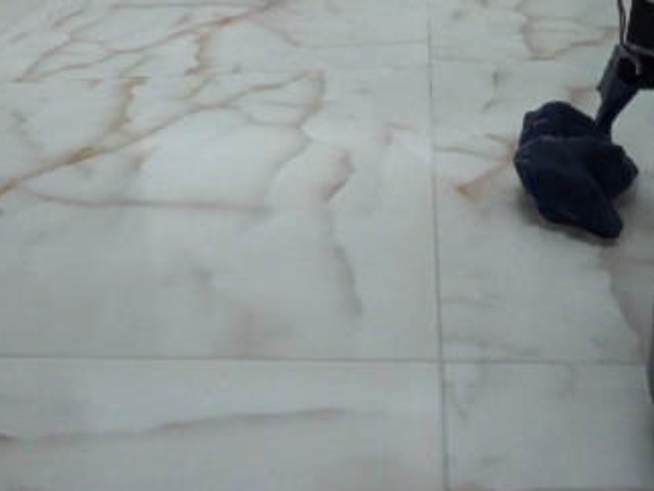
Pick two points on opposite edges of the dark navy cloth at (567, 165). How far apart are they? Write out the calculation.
Real size ≈ 8.6 cm
Opposite edges: (517, 151), (631, 183)
Size in pixels = √((631 − 517)² + (183 − 151)²) = 118 px
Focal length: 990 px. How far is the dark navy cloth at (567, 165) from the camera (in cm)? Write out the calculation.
Depth = focal length × real size / size in pixels = 990 × 8.6 / 118 = 72.2 cm
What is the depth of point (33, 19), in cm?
147.7
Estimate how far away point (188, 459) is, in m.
0.52
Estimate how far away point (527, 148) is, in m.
0.75
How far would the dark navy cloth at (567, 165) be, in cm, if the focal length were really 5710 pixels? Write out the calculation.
Depth = focal length × real size / size in pixels = 5710 × 8.6 / 118 = 416.2 cm
